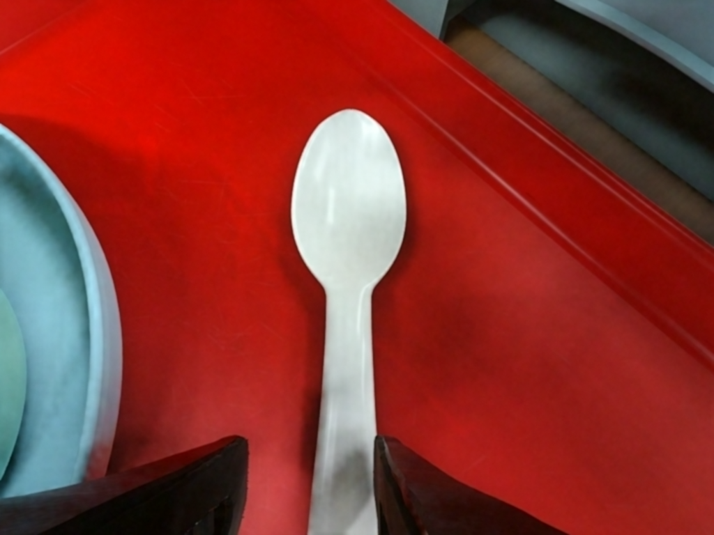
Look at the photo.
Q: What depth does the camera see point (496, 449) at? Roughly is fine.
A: Looks like 9 centimetres.
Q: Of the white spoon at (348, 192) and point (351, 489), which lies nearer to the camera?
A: Looks like point (351, 489).
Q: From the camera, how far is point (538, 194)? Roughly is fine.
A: I'd estimate 10 centimetres.
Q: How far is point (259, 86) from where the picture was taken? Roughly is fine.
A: Somewhere near 12 centimetres.
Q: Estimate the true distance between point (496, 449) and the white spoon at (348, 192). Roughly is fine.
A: Best guess: 8 centimetres.
